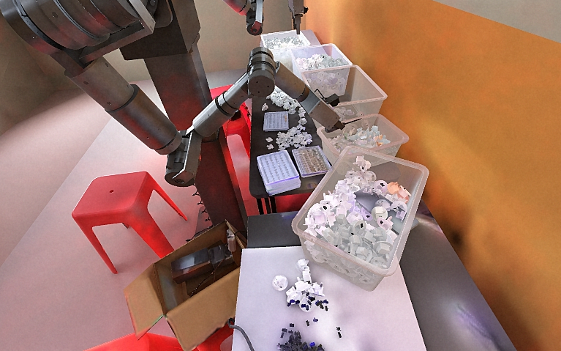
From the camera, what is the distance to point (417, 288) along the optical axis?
52.0 centimetres

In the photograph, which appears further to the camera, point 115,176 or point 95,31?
point 115,176

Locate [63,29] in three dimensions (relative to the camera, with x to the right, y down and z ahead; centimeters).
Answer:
(-31.2, -21.0, 36.3)

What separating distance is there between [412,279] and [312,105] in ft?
1.46

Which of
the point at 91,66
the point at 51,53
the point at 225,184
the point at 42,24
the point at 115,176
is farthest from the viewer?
the point at 115,176

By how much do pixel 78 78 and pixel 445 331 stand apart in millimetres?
794

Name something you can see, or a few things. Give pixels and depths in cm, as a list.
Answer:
- red stool (110, 203): 115.7 cm
- white tray (284, 171): 73.2 cm
- clear bin (341, 219): 51.1 cm

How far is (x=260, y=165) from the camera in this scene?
75.3 cm

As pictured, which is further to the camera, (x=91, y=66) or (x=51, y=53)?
(x=91, y=66)

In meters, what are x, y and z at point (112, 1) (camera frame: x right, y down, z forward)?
(-0.234, -0.243, 0.351)

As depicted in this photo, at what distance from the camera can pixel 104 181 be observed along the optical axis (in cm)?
127.1

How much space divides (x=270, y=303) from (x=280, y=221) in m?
0.20

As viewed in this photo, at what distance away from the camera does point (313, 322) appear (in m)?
0.48

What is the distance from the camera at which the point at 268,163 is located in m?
0.77

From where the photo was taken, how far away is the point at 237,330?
484 millimetres

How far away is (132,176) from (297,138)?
90.1 centimetres

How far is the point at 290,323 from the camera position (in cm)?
48.2

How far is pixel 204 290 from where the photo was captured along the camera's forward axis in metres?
0.71
